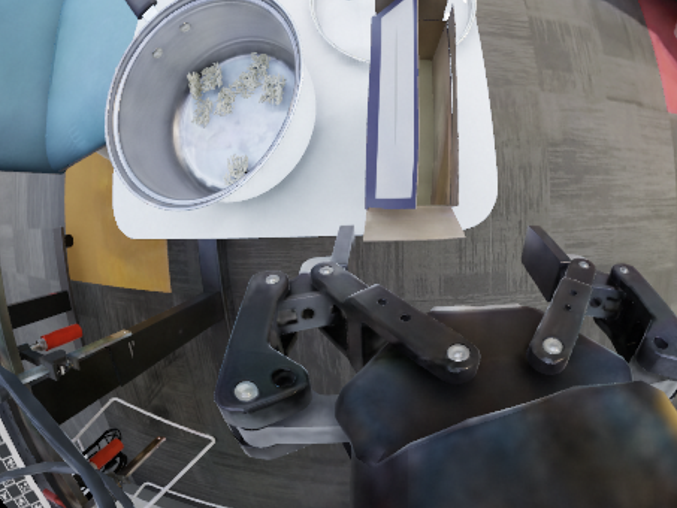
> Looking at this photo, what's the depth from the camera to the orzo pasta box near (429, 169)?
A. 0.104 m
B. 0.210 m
B
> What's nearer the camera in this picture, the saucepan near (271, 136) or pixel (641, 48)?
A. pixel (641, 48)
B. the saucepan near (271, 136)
B
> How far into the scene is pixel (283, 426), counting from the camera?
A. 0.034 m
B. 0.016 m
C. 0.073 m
C
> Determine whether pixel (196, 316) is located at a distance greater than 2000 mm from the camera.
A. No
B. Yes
A
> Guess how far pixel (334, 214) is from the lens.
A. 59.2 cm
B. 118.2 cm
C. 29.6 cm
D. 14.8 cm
C
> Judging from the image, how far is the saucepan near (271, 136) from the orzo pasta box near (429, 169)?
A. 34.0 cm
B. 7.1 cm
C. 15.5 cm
C
